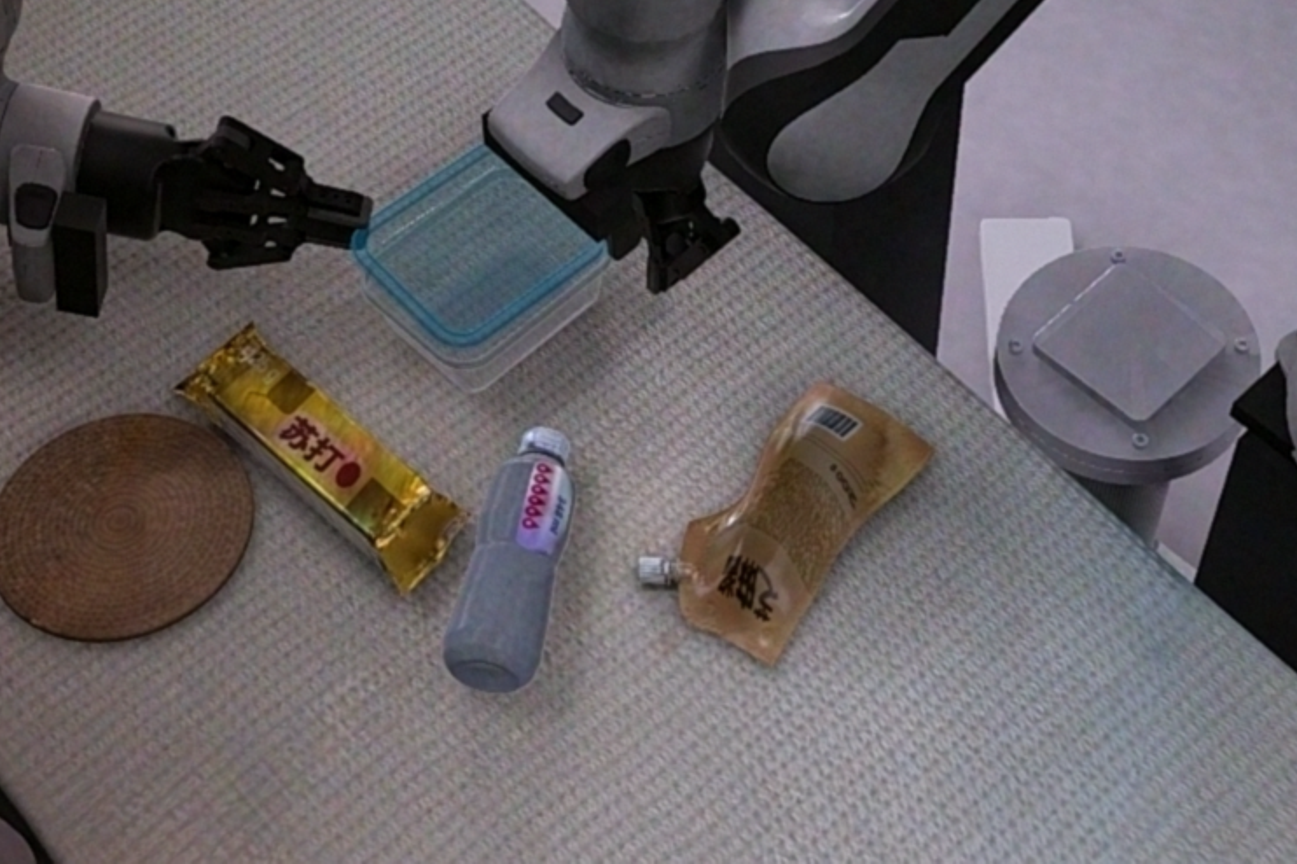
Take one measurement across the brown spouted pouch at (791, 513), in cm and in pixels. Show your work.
Actual size ≈ 18.3 cm
Edge pixels: (704, 630), (873, 405)
Size in pixels = √((873 - 704)² + (630 - 405)²) = 281 px
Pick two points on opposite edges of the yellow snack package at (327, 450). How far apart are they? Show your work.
Actual size ≈ 5.9 cm
Edge pixels: (293, 489), (354, 421)
Size in pixels = √((354 - 293)² + (489 - 421)²) = 91 px
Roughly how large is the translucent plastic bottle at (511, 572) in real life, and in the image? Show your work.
Actual size ≈ 15.0 cm
Edge pixels: (481, 692), (542, 451)
Size in pixels = √((542 - 481)² + (692 - 451)²) = 249 px
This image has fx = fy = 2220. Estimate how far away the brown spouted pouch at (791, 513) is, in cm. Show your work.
Depth = focal length × actual size / size in pixels = 2220 × 18.3 / 281 = 144.6 cm
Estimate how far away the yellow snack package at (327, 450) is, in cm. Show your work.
Depth = focal length × actual size / size in pixels = 2220 × 5.9 / 91 = 143.9 cm
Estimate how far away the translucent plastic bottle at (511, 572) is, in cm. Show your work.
Depth = focal length × actual size / size in pixels = 2220 × 15.0 / 249 = 133.7 cm
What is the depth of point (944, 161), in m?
1.728
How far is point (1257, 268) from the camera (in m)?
2.404
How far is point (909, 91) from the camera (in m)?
1.021
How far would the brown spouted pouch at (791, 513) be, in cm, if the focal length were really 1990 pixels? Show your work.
Depth = focal length × actual size / size in pixels = 1990 × 18.3 / 281 = 129.6 cm
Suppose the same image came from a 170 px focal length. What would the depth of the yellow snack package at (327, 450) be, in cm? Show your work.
Depth = focal length × actual size / size in pixels = 170 × 5.9 / 91 = 11.0 cm
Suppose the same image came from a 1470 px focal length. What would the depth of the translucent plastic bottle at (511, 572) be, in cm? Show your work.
Depth = focal length × actual size / size in pixels = 1470 × 15.0 / 249 = 88.6 cm
